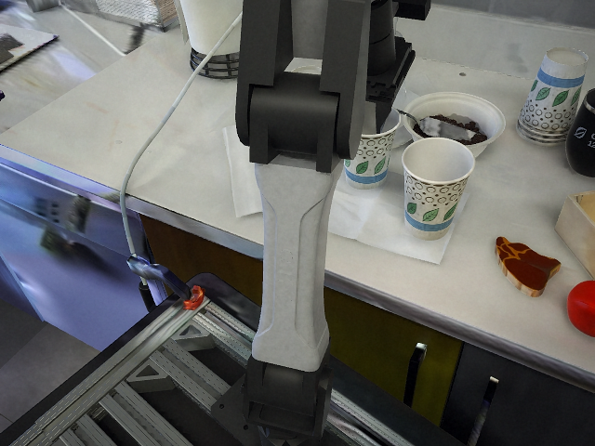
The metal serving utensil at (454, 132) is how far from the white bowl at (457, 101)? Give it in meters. ~0.064m
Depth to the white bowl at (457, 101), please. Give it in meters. Estimated at 0.888m.
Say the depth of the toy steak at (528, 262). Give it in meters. Somewhere near 0.678m.
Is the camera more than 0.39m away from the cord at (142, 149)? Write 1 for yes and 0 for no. 1
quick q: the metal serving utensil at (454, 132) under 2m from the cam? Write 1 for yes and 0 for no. 1
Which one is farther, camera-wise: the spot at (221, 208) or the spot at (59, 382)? The spot at (59, 382) is farther.
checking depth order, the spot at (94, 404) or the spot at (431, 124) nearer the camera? The spot at (94, 404) is closest.
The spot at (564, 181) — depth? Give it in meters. That's 0.804m.
